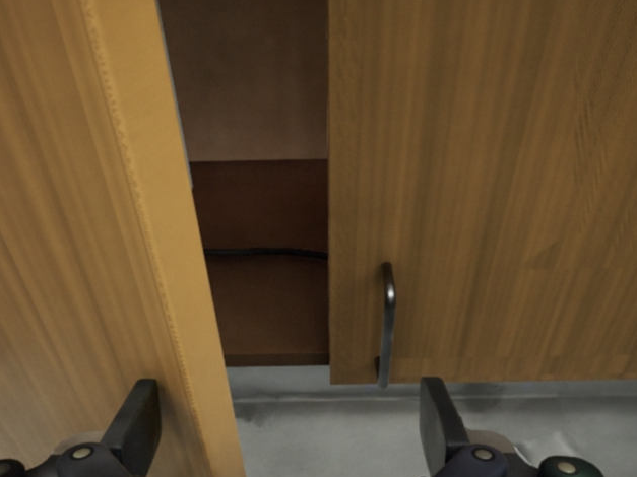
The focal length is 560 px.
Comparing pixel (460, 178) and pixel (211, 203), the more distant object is pixel (211, 203).
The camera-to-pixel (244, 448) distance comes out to 0.977 meters.
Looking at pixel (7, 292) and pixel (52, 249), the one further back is pixel (7, 292).
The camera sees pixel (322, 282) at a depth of 0.554 meters.
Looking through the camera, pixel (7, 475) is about 0.131 meters away.
